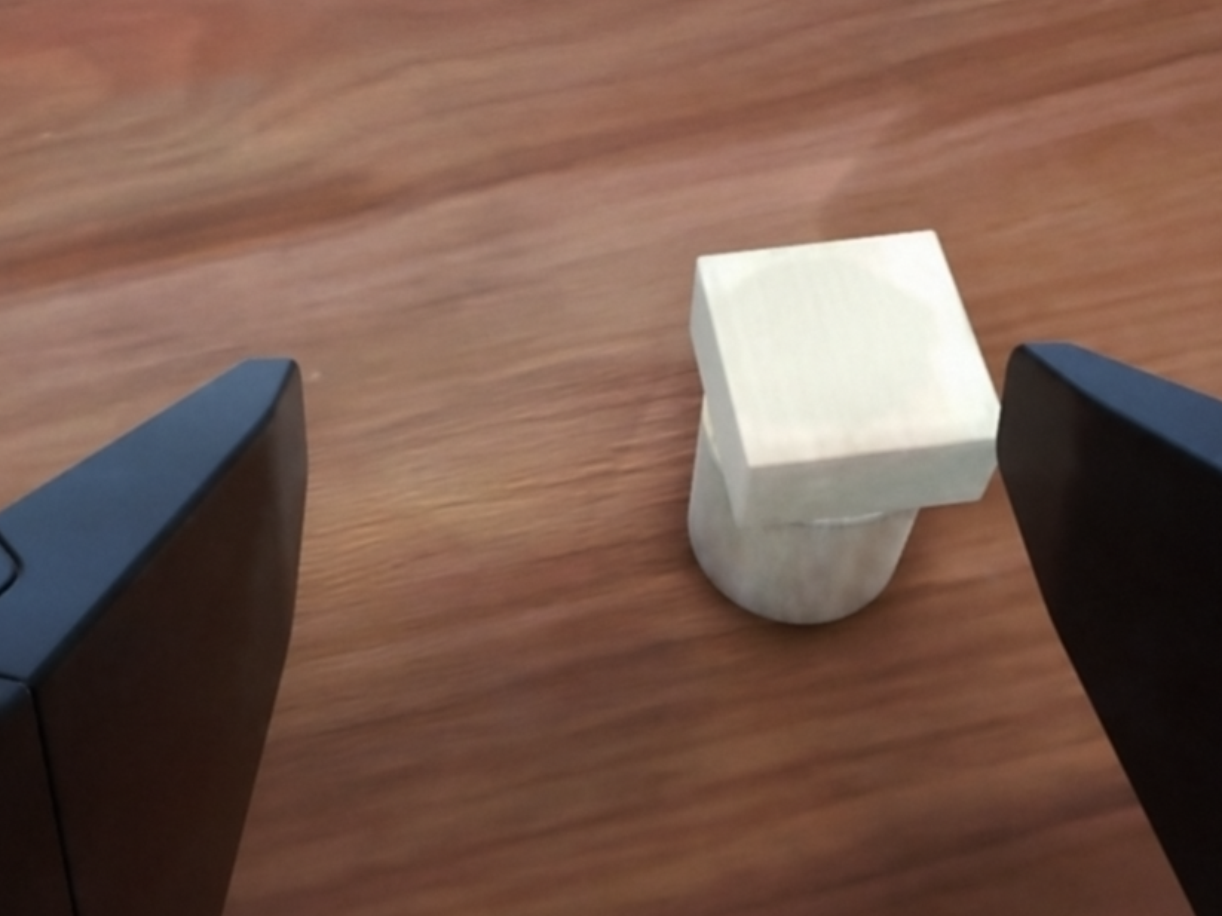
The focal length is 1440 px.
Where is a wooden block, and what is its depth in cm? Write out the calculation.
Pixel: (890, 392)
Opposite edges: (705, 394), (984, 361)
Size in pixels = √((984 - 705)² + (394 - 361)²) = 281 px
Real size ≈ 3.2 cm
Distance = focal length × real size / size in pixels = 1440 × 3.2 / 281 = 16.4 cm
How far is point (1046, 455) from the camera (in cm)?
10.3
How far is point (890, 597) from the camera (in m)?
0.193
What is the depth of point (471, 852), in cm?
17.6
